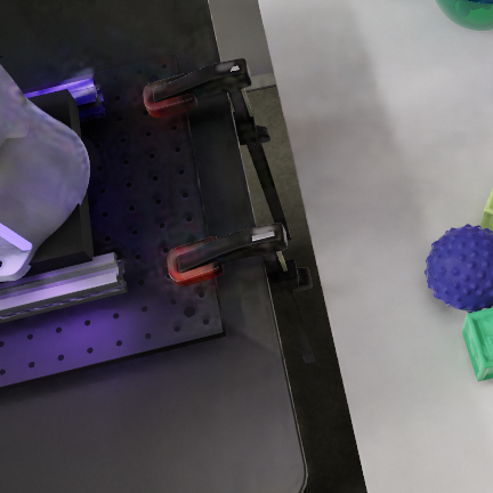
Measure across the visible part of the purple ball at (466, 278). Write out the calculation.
True size: about 8.1 cm
Edge pixels: (456, 309), (483, 228)
Apparent size = sqrt((483 - 456)^2 + (309 - 228)^2) = 85 px
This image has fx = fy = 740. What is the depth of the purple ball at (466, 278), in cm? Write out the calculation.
Distance from the camera = focal length * true size / apparent size = 740 * 8.1 / 85 = 70.5 cm
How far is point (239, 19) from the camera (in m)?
1.464
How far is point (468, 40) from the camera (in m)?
0.887
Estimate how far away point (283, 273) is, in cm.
69.9
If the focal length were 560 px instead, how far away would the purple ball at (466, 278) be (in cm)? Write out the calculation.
Distance from the camera = focal length * true size / apparent size = 560 * 8.1 / 85 = 53.4 cm
